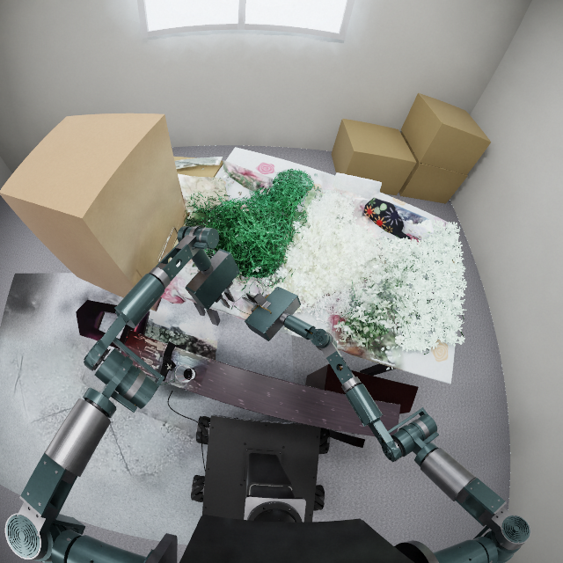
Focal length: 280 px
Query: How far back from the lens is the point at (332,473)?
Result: 52.7 inches
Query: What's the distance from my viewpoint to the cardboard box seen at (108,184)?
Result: 18.9 inches
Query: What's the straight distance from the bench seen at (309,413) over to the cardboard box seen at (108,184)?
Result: 40.4 inches
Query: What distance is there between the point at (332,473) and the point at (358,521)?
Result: 46.6 inches
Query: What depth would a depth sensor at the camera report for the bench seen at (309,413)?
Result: 40.0 inches
